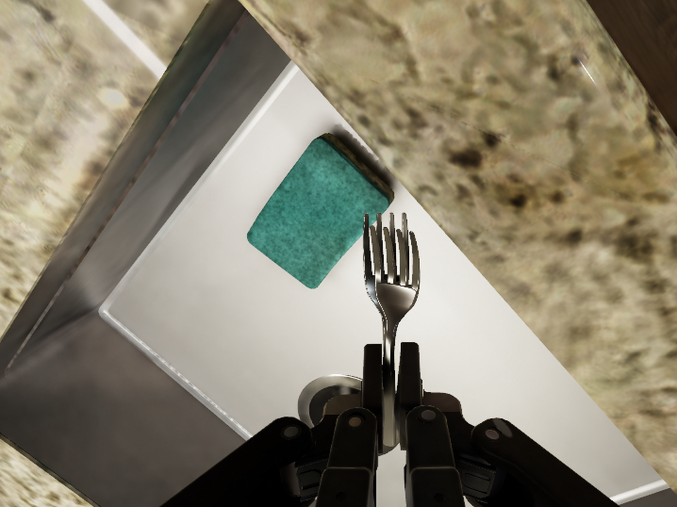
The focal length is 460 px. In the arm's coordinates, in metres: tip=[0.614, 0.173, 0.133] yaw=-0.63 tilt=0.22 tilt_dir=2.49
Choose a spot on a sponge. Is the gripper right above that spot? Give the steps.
Sponge: at (323, 177)
Going straight down, the gripper lands at: (447, 207)
Error right in the picture ≈ -0.087 m
Error up in the picture ≈ 0.023 m
Picture right, in the arm's axes = (cos(yaw), sin(yaw)) = (cos(-0.63), sin(-0.63)) = (0.808, -0.589)
Picture up, in the arm's axes = (-sin(yaw), cos(yaw)) = (0.589, 0.808)
Move = error right × picture right + error up × picture up = -0.087 × (0.808, -0.589) + 0.023 × (0.589, 0.808) = (-0.057, 0.070) m
Goal = tip + move = (0.614, 0.173) + (-0.057, 0.070) = (0.557, 0.243) m
Distance to move = √((-0.057)² + 0.070²) = 0.090 m
Lined up (within 0.02 m)? 0.090 ≥ 0.02, so no
